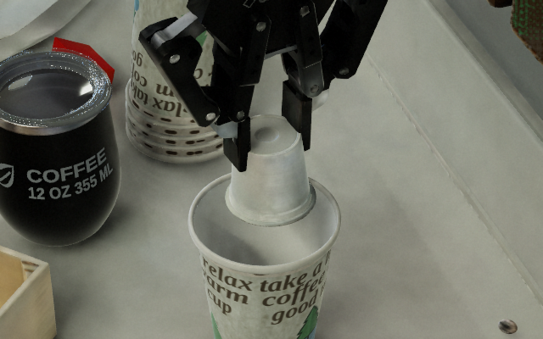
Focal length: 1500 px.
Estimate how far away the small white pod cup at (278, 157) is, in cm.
83.3
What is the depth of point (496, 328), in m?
0.970
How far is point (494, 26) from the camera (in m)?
1.000
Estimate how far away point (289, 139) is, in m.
0.827
